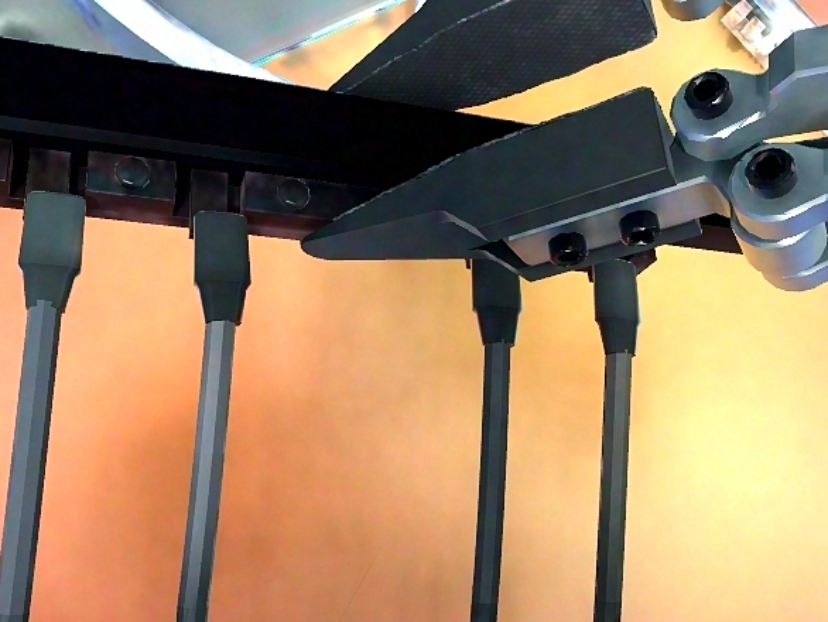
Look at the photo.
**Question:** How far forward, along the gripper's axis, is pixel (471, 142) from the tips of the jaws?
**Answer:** Approx. 16 mm.

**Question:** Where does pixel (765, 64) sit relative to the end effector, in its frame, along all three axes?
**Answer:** 143 mm right, then 95 mm up, then 206 mm forward.

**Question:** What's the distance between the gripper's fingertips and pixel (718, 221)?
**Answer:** Approx. 93 mm.

